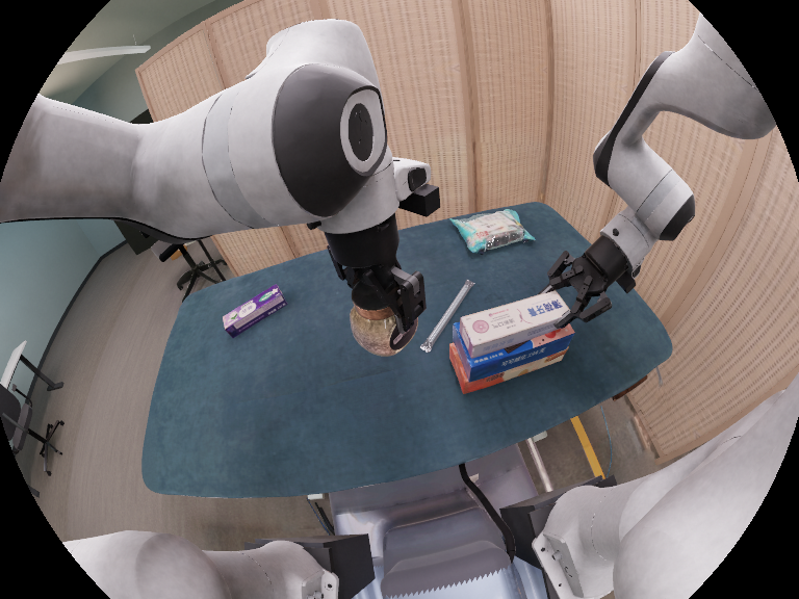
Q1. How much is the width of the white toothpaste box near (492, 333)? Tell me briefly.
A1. About 70 millimetres, judging by the image.

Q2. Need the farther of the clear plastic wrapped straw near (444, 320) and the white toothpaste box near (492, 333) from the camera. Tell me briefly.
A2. That would be the clear plastic wrapped straw.

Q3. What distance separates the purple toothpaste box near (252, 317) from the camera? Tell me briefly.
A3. Somewhere near 697 millimetres.

